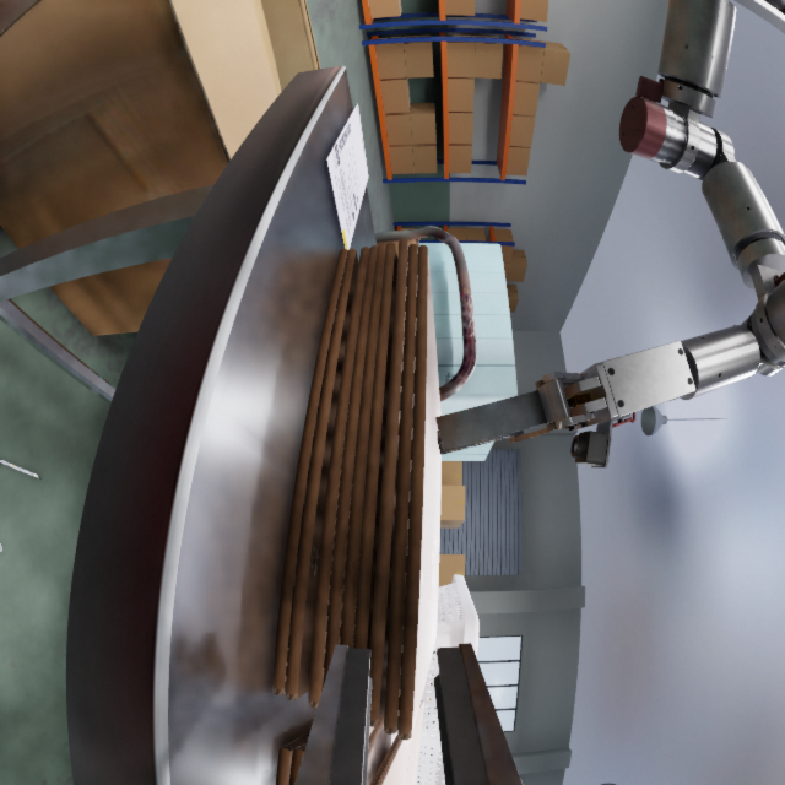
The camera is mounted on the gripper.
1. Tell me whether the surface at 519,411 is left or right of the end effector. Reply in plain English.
The side of the gripper that the surface at 519,411 is on is the right.
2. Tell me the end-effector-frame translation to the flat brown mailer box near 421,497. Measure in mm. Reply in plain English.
The displacement from the fingertips to the flat brown mailer box near 421,497 in the end-effector frame is 9 mm right, 42 mm up and 59 mm forward.
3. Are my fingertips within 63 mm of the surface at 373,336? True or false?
false
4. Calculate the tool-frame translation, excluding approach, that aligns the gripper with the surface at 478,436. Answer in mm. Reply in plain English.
To line the gripper up with the surface at 478,436 in its own frame, it should move 48 mm right and 52 mm up.
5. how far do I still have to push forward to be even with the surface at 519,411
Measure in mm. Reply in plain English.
Along the gripper's pointing direction, the surface at 519,411 lies ahead of the fingertips by 127 mm.
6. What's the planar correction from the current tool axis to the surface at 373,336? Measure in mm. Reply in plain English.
The sideways and vertical offset from the gripper's axis to the surface at 373,336 is 14 mm left and 111 mm up.
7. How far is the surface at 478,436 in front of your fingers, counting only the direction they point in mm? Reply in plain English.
In the pointing direction, the distance still to close between the jaws and the surface at 478,436 is 127 mm.
